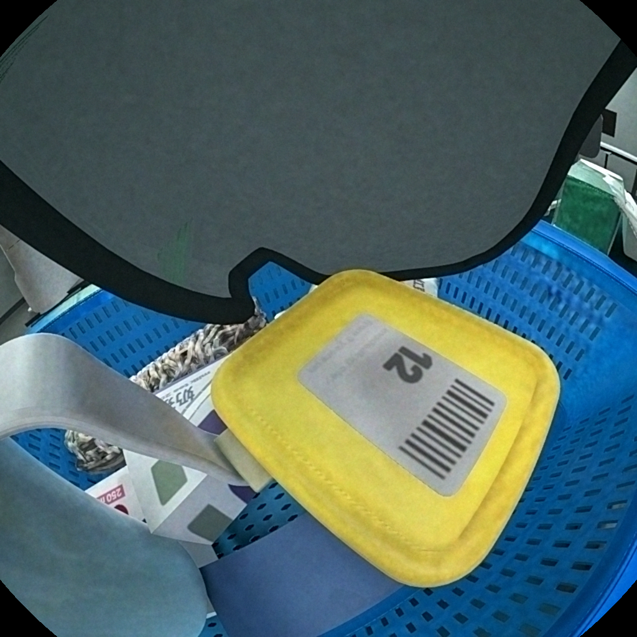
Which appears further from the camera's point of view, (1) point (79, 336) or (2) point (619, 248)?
(2) point (619, 248)

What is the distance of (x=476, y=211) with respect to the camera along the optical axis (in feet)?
0.257

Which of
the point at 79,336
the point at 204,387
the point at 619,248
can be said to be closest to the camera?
the point at 204,387

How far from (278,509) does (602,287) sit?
20.5 centimetres

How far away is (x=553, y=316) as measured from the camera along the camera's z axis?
0.122m

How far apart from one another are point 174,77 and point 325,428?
0.277 feet

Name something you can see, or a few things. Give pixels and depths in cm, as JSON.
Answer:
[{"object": "yellow lidded tub", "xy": [424, 453], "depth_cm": 5.3}]

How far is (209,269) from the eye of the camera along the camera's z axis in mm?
91

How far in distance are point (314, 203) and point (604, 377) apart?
169 mm

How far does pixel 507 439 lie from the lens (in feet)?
0.166

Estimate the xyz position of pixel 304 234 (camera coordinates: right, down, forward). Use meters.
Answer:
(-0.004, -0.026, 0.086)

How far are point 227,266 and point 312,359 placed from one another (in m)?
0.046

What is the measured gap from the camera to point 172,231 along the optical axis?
2.93 inches

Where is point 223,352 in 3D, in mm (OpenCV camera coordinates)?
(-56, 20, 160)

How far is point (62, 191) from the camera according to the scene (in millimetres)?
47

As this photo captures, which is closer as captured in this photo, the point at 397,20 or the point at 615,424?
the point at 397,20

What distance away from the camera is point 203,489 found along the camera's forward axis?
0.265 feet

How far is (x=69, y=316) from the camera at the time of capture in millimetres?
137
